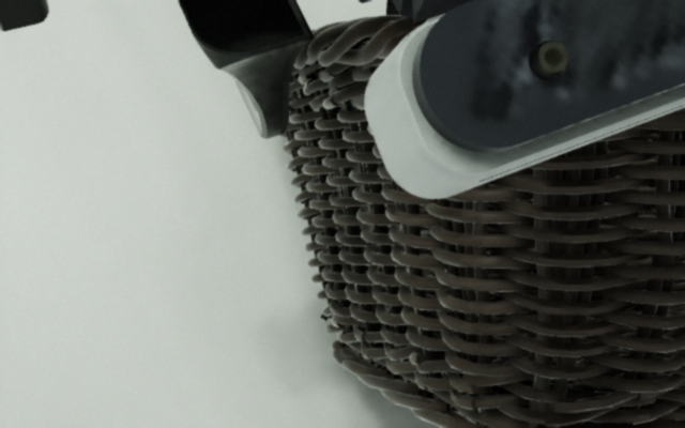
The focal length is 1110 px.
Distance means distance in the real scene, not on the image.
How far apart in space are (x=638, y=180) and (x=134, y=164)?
0.677 feet

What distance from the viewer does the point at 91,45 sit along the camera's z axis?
1.317 ft

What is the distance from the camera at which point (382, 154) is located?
0.179 metres

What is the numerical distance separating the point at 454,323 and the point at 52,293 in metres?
0.165

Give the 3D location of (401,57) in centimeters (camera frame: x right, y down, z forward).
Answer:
(0.9, -2.3, 16.2)

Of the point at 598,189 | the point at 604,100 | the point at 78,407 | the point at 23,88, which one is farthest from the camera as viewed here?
the point at 23,88

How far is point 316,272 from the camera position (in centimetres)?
39.4

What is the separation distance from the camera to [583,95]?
0.533 ft

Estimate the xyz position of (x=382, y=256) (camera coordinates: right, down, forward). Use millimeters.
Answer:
(10, 11, 287)

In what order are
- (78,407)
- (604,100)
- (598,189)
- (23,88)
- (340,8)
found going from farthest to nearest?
(340,8) > (23,88) > (78,407) > (598,189) > (604,100)

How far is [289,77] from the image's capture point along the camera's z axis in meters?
0.262

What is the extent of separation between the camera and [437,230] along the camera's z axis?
0.836 feet

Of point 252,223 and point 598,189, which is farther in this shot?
point 252,223

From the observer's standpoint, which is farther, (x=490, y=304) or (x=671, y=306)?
(x=671, y=306)

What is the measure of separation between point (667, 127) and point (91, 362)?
0.697ft

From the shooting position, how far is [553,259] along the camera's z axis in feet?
0.779

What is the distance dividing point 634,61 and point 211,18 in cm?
9.8

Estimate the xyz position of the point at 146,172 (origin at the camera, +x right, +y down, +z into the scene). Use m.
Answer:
(-0.069, -0.015, 0.391)

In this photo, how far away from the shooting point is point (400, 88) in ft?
0.530

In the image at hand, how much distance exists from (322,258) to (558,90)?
0.584 feet

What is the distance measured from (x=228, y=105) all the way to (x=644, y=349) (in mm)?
208

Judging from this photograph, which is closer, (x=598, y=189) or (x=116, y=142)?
(x=598, y=189)

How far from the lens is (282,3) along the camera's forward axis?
23.3 centimetres
